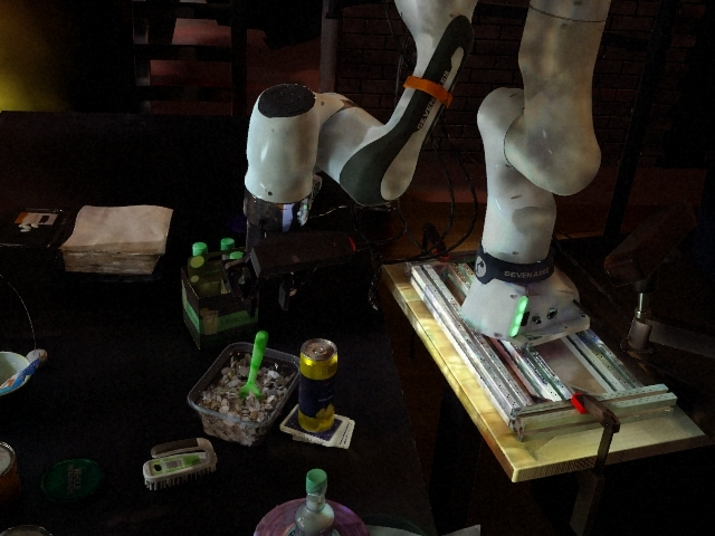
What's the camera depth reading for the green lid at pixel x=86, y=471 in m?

1.22 m

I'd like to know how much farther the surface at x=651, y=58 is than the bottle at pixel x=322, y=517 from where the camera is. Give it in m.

0.58 m

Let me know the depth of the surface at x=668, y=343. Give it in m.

0.86 m

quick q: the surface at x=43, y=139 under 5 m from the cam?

Yes

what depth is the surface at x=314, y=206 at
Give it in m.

2.01 m

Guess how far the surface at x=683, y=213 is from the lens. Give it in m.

0.85 m

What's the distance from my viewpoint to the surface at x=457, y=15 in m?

1.02 m

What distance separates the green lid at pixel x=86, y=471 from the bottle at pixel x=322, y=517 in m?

0.39 m

